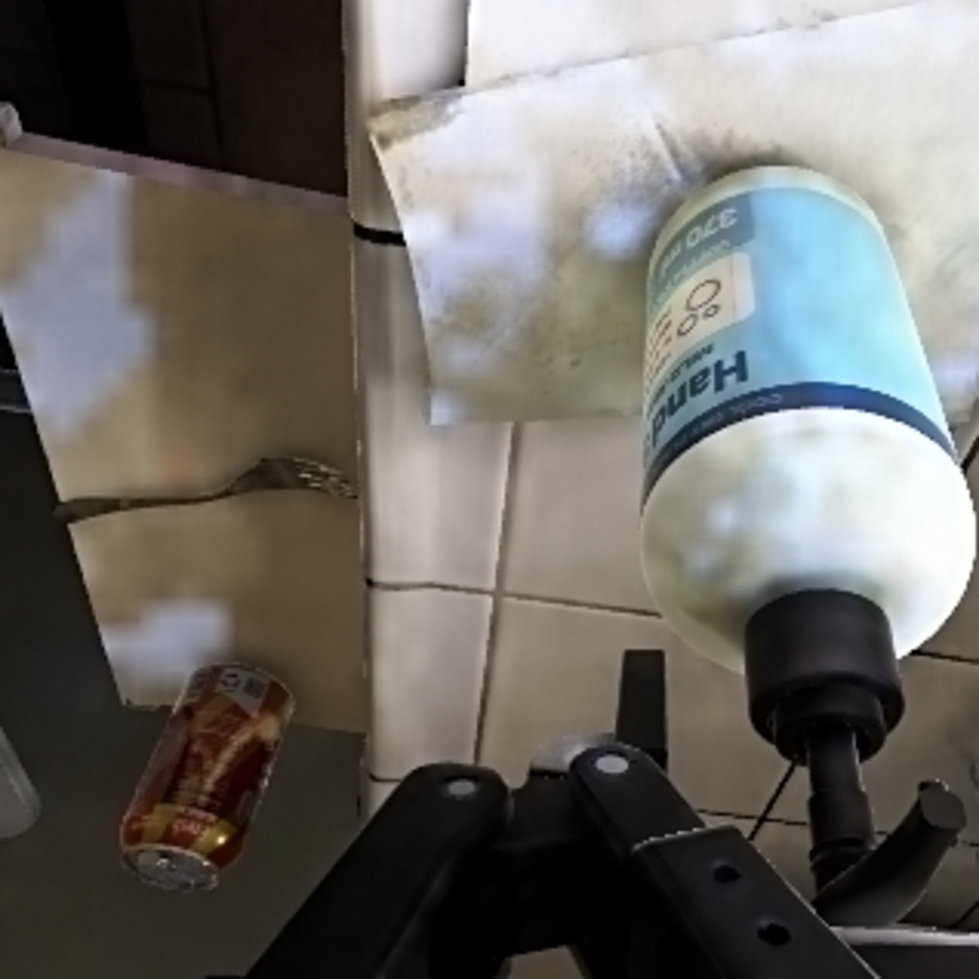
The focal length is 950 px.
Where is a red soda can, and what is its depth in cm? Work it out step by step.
Pixel: (244, 737)
Opposite edges: (151, 758), (261, 797)
Apparent span = sqrt((261 - 151)^2 + (797 - 758)^2) = 117 px
Physical span ≈ 6.4 cm
Depth = focal length * physical span / apparent span = 950 * 6.4 / 117 = 52.0 cm
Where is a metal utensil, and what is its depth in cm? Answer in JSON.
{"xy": [278, 472], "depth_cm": 47.2}
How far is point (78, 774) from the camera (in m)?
1.070
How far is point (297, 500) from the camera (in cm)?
48.9
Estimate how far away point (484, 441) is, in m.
0.322
